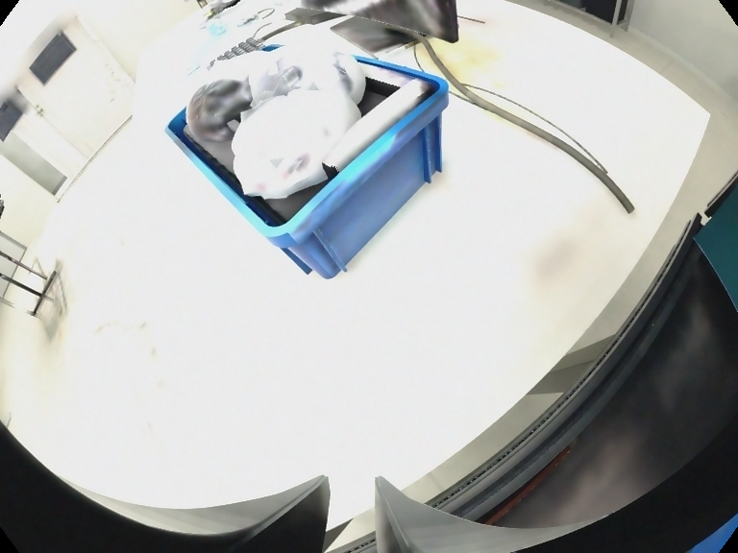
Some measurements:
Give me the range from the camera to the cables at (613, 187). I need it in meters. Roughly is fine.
0.21 meters
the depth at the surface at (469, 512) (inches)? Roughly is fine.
5 inches
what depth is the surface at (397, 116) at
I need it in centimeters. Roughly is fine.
18 centimeters
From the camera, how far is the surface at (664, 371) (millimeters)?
140 millimeters
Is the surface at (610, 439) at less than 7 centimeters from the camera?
No
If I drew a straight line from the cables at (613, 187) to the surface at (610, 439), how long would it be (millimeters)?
209 millimeters
